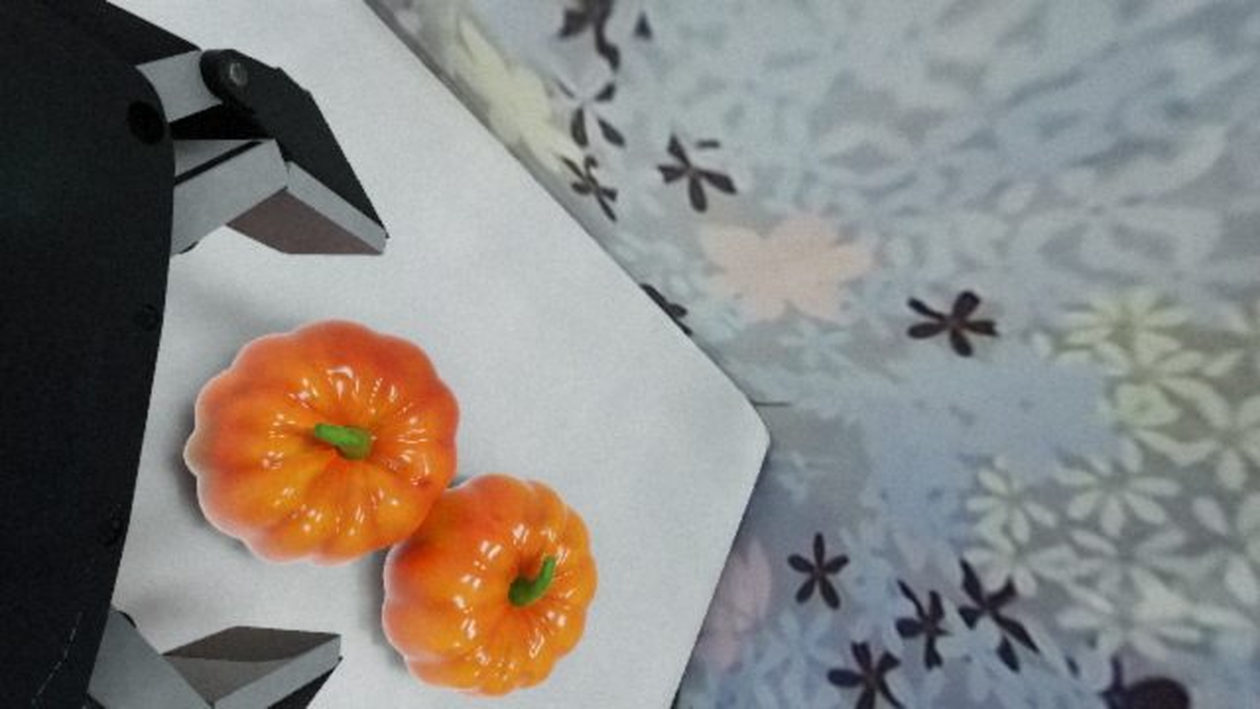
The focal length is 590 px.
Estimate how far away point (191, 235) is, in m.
0.091
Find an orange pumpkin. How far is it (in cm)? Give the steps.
Location: (317, 408)
Edge pixels: (289, 332), (363, 555)
Apparent size = sqrt((363 - 289)^2 + (555 - 332)^2) = 235 px
Actual size: about 7.6 cm
Depth = focal length * actual size / apparent size = 590 * 7.6 / 235 = 19.1 cm
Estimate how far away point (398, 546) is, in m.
0.228
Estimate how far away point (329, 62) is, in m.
0.257
